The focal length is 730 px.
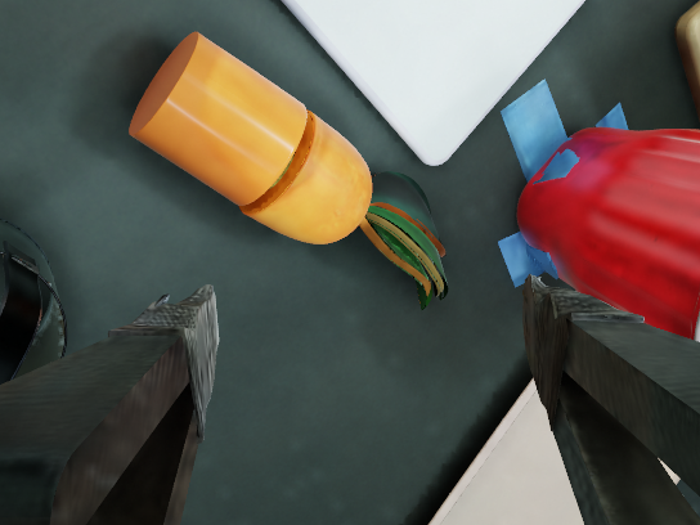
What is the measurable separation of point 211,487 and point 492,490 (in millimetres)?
149

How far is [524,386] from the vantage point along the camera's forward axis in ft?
1.163

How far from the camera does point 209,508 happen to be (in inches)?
11.62

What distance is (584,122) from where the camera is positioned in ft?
1.033

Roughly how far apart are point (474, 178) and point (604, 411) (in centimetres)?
18.3

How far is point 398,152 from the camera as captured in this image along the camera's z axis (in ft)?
0.912

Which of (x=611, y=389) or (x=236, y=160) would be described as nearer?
(x=611, y=389)

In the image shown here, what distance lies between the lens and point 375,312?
0.299m

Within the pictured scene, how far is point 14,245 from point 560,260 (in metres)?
0.196

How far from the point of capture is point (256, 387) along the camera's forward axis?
286 millimetres

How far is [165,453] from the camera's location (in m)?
0.119

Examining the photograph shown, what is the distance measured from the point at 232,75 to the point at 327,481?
0.188 metres

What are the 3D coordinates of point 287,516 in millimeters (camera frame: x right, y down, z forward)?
(-27, 110, 315)

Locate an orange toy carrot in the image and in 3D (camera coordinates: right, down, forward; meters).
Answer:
[340,203], at (-0.003, -0.018, 0.230)

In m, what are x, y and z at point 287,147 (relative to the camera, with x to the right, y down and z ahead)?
(-0.018, -0.034, 0.215)

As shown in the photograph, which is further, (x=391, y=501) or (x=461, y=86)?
(x=391, y=501)

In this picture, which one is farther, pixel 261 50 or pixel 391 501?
pixel 391 501

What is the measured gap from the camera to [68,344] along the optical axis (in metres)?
0.245
